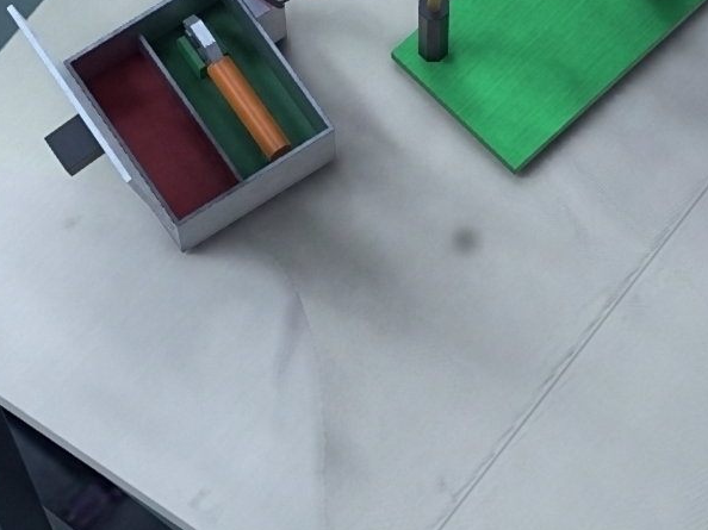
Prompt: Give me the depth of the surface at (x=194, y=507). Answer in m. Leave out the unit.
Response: 1.83

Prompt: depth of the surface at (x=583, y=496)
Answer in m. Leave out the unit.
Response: 1.83

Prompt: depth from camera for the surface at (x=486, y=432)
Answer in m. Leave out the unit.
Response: 1.85

